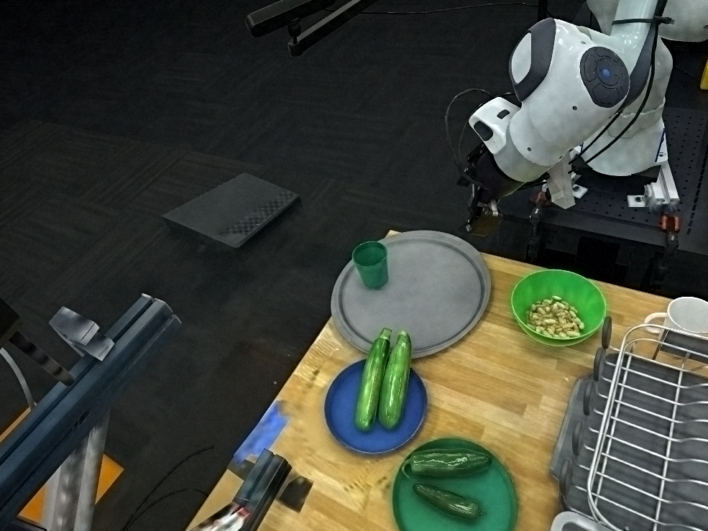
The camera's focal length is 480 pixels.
- Which is further off, the small pepper at pixel (436,498) or the long green vegetable at pixel (390,383)?
A) the long green vegetable
B) the small pepper
- A
- How far away does the green cup at pixel (368,253) sit from the point where this was shot?
A) 521mm
B) 1055mm
C) 1502mm
D) 741mm
- B
- Distance of the dark green pepper at pixel (458,460) relative to the long green vegetable at pixel (390,383)?
A) 165mm
B) 277mm
C) 98mm
- A
- quick q: the dark green pepper at pixel (458,460) farther from cam than the green bowl at pixel (542,289)?
A) No
B) Yes
- A
- The green bowl at pixel (542,289) to the spot at pixel (620,169), how far?
A) 332mm
B) 664mm
C) 2644mm
D) 1324mm
- A
